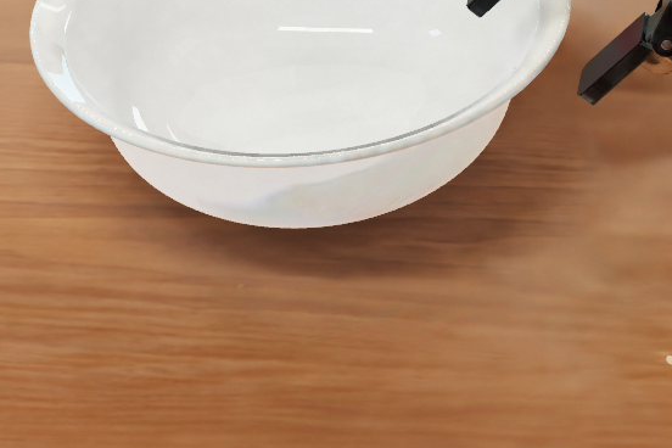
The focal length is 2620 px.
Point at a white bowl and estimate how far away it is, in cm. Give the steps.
Pixel: (242, 98)
Edges: (31, 48), (557, 48)
Span in pixels = 557 - 31 = 526 px
Physical span ≈ 20.0 cm
Distance = focal length · physical span / span in pixels = 2620 · 20.0 / 526 = 99.6 cm
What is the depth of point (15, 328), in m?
0.968
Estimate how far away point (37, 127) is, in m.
1.072
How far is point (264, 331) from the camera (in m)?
0.963
